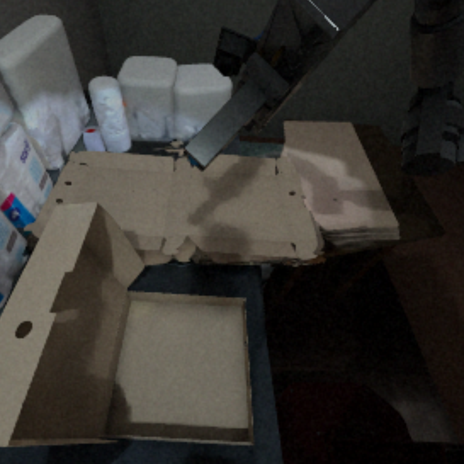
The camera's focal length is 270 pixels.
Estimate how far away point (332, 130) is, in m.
1.249
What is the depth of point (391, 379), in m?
1.414
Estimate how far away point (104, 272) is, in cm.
45.8
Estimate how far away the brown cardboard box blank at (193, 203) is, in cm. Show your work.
True size ≈ 64.9 cm
Edges: (47, 198), (307, 208)
Apparent size = √((307 − 47)² + (208 − 198)²) = 260 px
Depth = focal length × true size ÷ apparent size = 270 × 64.9 ÷ 260 = 67.4 cm
